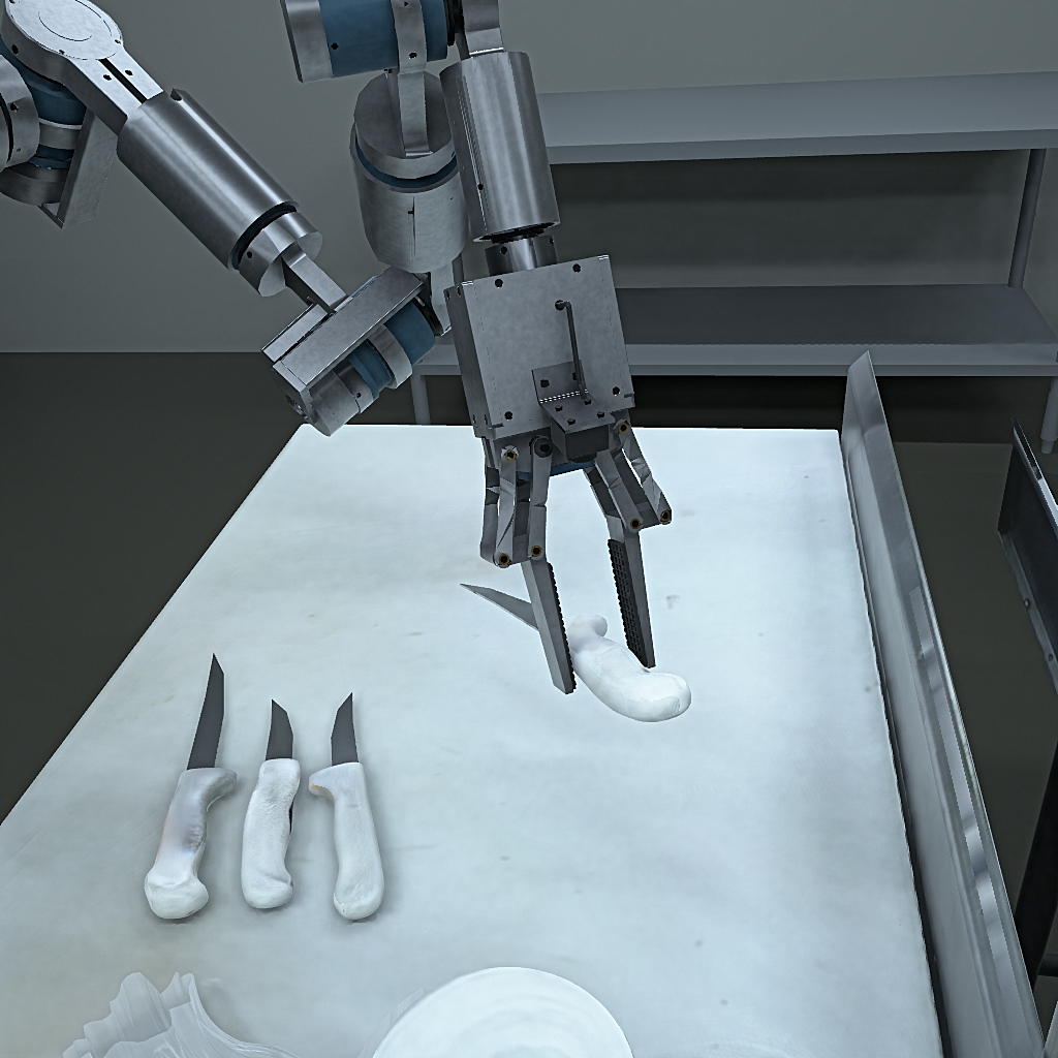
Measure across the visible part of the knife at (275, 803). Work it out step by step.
Physical size ≈ 3.1 cm
Edge pixels: (249, 802), (293, 805)
Apparent size = √((293 - 249)² + (805 - 802)²) = 44 px
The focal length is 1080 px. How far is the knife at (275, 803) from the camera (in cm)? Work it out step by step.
Depth = focal length · physical size / apparent size = 1080 · 3.1 / 44 = 76.1 cm
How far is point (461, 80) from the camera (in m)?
0.531
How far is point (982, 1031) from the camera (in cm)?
54.0
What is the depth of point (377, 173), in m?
0.640
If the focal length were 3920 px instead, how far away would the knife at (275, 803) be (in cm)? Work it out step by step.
Depth = focal length · physical size / apparent size = 3920 · 3.1 / 44 = 276.2 cm
